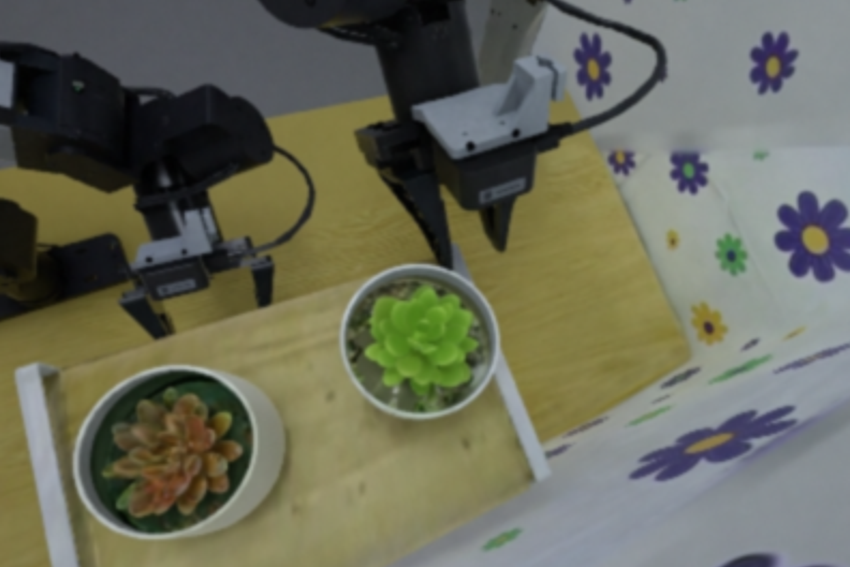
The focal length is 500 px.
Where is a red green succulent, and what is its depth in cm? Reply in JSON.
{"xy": [209, 475], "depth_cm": 26.9}
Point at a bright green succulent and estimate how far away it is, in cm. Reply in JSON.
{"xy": [451, 344], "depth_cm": 27.8}
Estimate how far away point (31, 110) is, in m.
0.359
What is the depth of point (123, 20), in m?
1.566
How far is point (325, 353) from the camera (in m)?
0.366
